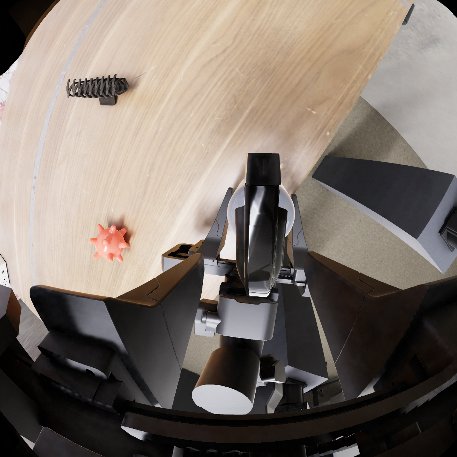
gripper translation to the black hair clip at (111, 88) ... left by 0.194 m / up by 0.166 m / forward by 0.193 m
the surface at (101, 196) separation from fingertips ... 0.316 m
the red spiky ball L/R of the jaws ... left
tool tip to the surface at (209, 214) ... 0.197 m
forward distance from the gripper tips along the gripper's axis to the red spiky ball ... 0.163 m
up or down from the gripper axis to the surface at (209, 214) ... down
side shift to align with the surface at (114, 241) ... left by 0.193 m
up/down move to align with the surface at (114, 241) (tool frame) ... down by 0.068 m
